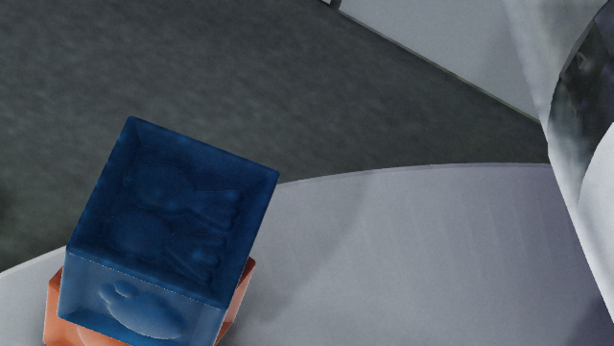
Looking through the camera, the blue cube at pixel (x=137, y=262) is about 42 centimeters away.
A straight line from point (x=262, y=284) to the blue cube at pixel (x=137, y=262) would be 13 centimeters long.
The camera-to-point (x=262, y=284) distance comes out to 54 centimeters.
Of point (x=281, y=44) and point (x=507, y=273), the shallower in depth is point (x=507, y=273).
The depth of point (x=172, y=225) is 43 centimeters.
